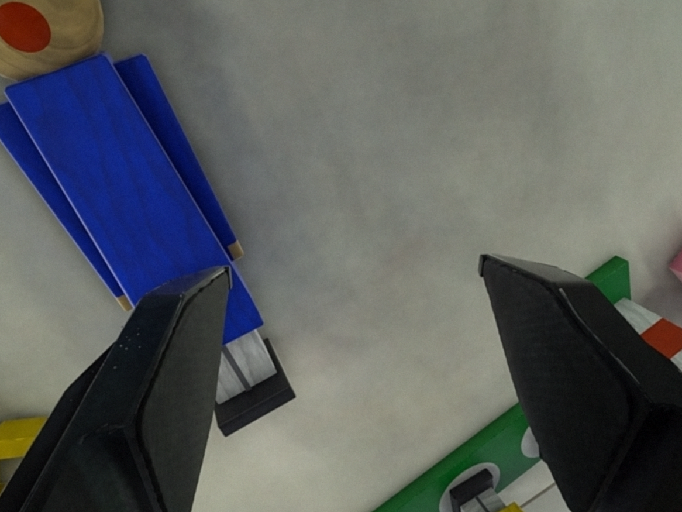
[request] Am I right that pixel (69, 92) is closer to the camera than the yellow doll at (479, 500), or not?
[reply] Yes.
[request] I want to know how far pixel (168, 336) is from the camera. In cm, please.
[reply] 6.5 centimetres.
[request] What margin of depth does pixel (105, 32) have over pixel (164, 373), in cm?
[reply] 5.7 centimetres.
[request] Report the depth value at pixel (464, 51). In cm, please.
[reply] 16.1 centimetres.
